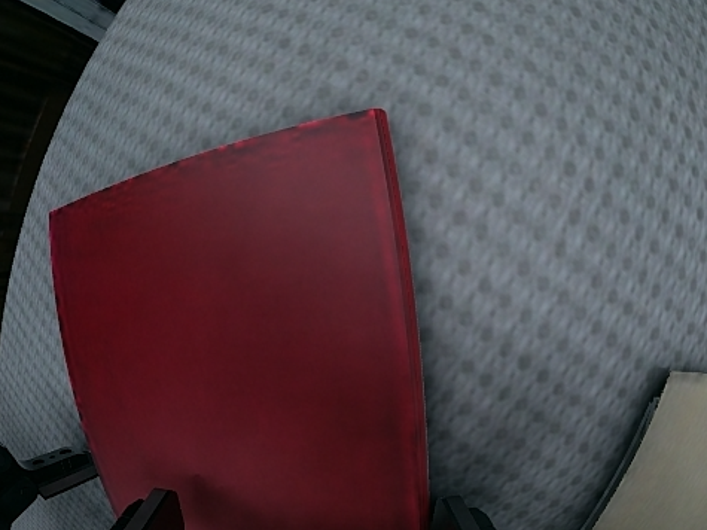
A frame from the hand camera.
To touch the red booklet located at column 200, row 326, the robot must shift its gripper 3.2 centimetres left, 6.4 centimetres up and 0.5 centimetres forward.
